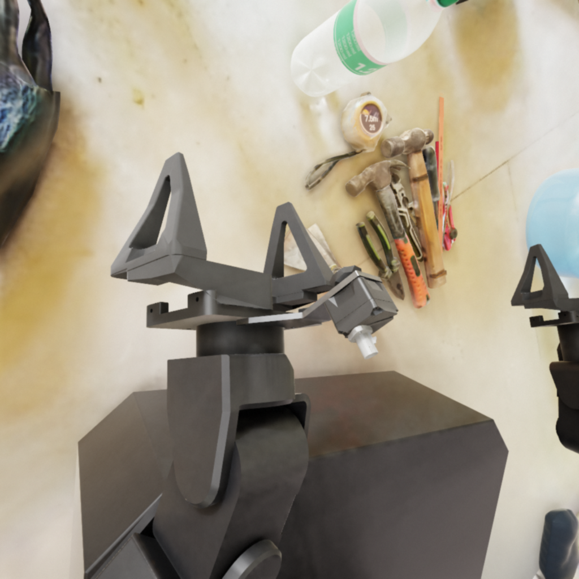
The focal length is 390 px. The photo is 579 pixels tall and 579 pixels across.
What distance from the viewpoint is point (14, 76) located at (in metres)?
0.360

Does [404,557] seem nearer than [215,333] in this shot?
No

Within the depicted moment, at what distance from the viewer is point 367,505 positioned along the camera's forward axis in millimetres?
473

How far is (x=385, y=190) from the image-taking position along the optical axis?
0.690 meters

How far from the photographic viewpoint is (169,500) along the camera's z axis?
23.4 centimetres

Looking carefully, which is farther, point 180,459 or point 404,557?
point 404,557

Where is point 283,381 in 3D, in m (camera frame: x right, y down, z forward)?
(-0.003, 0.054, 0.225)

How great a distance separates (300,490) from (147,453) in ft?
0.542

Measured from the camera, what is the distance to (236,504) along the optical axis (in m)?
0.199

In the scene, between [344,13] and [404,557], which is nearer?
[344,13]

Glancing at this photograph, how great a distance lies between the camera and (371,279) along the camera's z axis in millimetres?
196

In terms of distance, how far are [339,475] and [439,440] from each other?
6.58 inches

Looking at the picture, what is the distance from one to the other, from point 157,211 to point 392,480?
0.438 m

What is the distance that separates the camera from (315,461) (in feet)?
1.369

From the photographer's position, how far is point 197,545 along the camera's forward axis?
0.213 metres

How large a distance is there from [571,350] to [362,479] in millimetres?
298

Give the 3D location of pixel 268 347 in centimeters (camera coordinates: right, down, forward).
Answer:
(-1.2, 3.5, 23.1)
